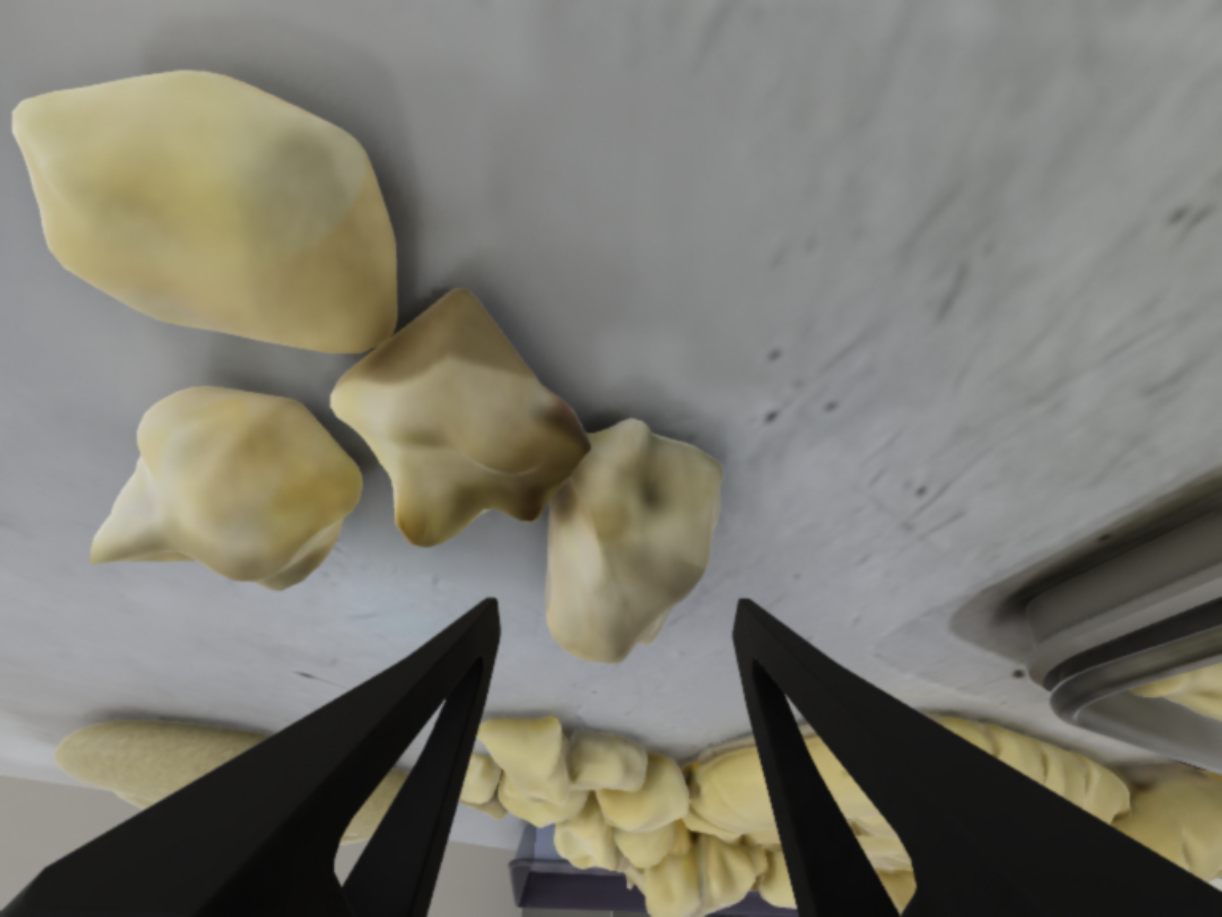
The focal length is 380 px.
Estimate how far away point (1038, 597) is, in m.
0.17
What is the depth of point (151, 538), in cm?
9.7
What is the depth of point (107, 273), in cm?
6.6
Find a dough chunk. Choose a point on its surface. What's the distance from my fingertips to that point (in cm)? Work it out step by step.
Where the fingertips would meet: pixel (615, 617), depth ≈ 10.9 cm
Dough chunk: pixel (517, 741), depth ≈ 25.2 cm
Ahead = object depth - fingertip depth = 25.2 - 10.9 = 14.3 cm
Right of the fingertips ≈ -6.3 cm
Down from the fingertips ≈ 14.1 cm
Total distance = √(ahead² + right² + down²) = √(14.3² + (-6.3)² + 14.1²) = 21.0 cm
